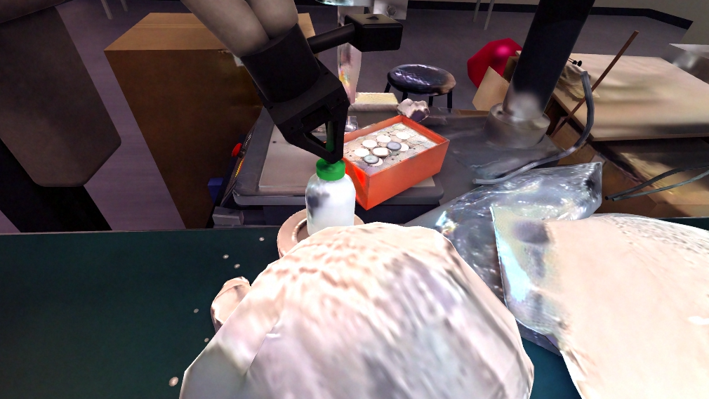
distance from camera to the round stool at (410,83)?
about 52.2 inches
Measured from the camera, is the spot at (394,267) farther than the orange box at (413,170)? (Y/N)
N
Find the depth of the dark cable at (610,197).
about 23.6 inches
